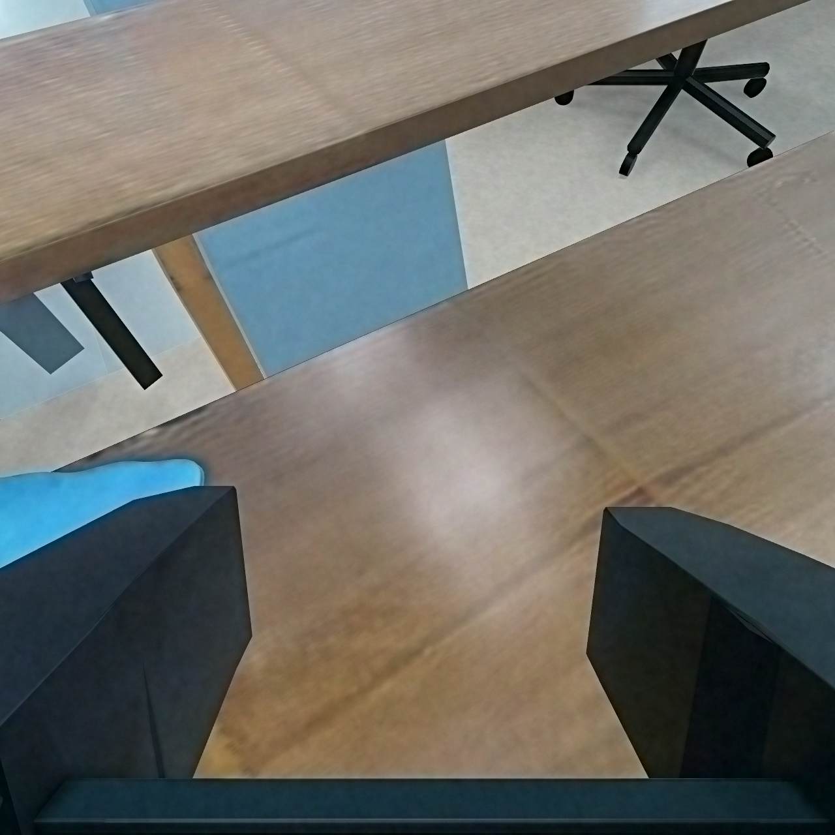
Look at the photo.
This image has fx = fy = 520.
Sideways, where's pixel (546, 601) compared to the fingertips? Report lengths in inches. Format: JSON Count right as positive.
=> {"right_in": 2.1}
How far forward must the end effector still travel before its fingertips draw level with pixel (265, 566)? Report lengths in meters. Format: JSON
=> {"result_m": 0.131}
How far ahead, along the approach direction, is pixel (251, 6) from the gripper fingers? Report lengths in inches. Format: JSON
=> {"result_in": 9.4}
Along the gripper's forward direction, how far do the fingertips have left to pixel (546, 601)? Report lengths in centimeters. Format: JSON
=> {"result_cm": 11.9}
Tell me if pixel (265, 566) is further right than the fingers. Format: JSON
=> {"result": false}
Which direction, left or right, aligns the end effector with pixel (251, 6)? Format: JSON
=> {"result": "left"}
